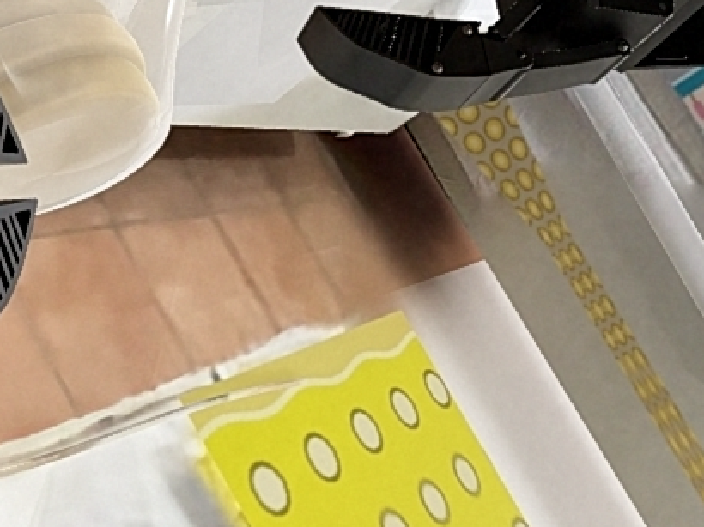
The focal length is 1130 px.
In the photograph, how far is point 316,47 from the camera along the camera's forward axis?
1.299 feet

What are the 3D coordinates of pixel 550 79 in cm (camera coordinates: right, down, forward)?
(7.5, -6.9, 42.5)

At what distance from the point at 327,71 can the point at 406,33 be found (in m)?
0.031

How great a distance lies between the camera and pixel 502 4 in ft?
1.506

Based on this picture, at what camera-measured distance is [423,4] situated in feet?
3.885

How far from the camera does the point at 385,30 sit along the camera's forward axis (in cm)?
38.9

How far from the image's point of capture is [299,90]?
4.020ft

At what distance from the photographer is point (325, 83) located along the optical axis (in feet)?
4.109

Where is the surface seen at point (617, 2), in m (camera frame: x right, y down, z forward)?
(0.098, -0.096, 0.415)

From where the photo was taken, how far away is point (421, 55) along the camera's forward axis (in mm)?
391

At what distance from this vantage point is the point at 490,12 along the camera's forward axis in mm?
1248

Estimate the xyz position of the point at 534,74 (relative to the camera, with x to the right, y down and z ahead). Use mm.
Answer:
(67, -69, 415)

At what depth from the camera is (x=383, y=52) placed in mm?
391
